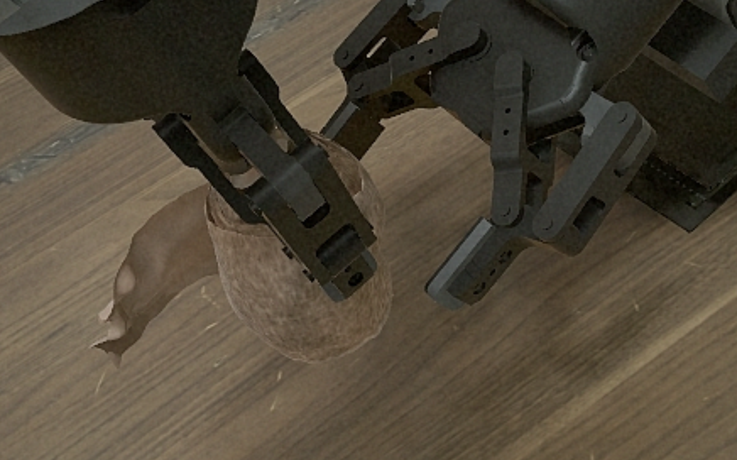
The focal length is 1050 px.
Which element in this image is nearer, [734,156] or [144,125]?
[734,156]

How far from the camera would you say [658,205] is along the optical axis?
0.57 meters

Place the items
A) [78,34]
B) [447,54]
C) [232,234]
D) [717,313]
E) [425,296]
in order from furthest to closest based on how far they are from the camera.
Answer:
[425,296] > [717,313] > [447,54] > [232,234] > [78,34]

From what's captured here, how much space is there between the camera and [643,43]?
41.2 centimetres

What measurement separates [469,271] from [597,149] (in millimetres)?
68

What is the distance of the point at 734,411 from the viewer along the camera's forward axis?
487 millimetres

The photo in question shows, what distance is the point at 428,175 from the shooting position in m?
0.61

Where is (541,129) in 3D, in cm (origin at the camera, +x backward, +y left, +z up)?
(-41.7, -6.9, 4.0)

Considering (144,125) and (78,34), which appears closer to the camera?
(78,34)

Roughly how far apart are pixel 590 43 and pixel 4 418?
358 millimetres

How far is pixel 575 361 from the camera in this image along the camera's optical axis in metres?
0.52

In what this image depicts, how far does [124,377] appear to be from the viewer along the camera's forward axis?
0.56 metres

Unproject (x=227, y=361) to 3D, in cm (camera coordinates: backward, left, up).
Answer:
(-55.3, 7.4, -6.9)

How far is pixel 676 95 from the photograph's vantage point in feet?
1.92

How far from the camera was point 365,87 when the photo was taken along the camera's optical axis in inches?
17.88

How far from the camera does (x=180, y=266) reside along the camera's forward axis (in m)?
0.44

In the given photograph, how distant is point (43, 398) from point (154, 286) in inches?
6.71

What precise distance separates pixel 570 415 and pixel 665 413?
0.146 feet

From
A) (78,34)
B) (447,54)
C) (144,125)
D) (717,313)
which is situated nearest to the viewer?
(78,34)

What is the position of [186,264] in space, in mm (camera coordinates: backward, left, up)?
(-447, 77, -15)

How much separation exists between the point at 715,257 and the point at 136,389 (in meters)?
0.31

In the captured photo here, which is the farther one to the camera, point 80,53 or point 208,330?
point 208,330
